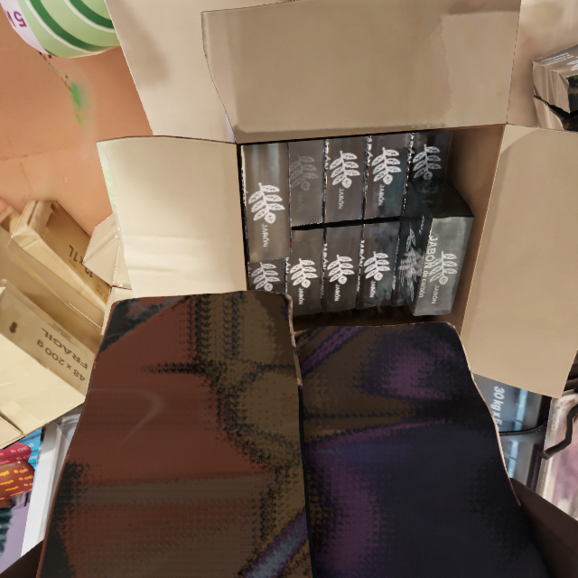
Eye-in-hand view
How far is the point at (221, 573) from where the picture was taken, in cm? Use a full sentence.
In this image, the depth of the point at (221, 573) is roughly 7.3 centimetres.

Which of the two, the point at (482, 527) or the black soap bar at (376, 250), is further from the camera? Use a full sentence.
Between the point at (482, 527) and the black soap bar at (376, 250), the greater distance from the camera belongs to the black soap bar at (376, 250).

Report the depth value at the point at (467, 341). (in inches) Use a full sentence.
Relative to the camera, the point at (467, 341) sits at a depth of 20.9 inches.

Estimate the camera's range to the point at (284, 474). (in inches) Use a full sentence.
The estimated depth of the point at (284, 474) from the camera is 3.3 inches.

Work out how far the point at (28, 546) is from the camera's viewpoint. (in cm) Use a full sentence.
Relative to the camera, the point at (28, 546) sits at a depth of 131.9 centimetres.

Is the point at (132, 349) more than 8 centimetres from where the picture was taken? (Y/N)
Y

